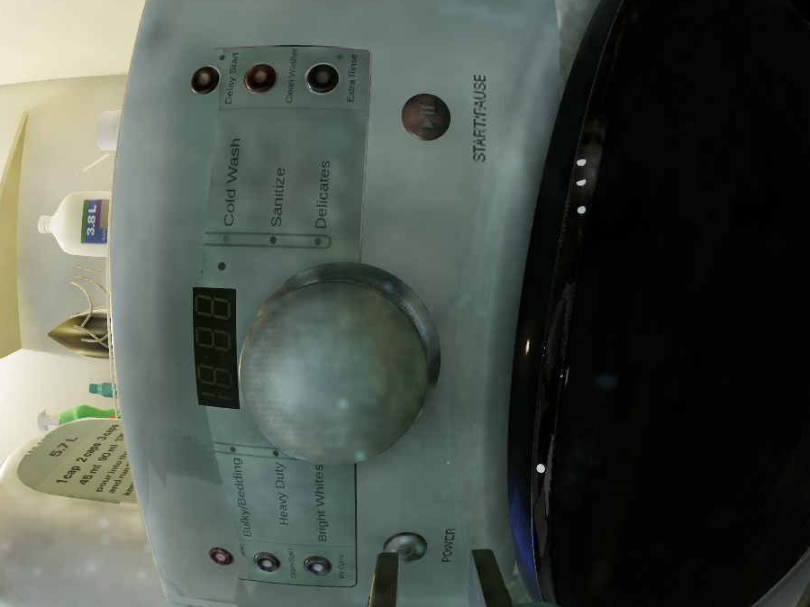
The in-plane displacement between the gripper axis and the start button at (420, 113) amounts to 0.4 cm to the left and 14.2 cm up.
The end effector points straight at the spot at pixel (391, 218) after shifting 1.3 cm to the left and 10.9 cm up.
On the wrist cam picture, the spot at pixel (789, 355) is away from where the fingers aim, vertically, by 5.5 cm up.
The straight-line distance between the gripper tips and the power button at (407, 548) is 3.9 cm.
The fingertips would draw even with the start button at (420, 113) after a forward move of 1.0 cm.
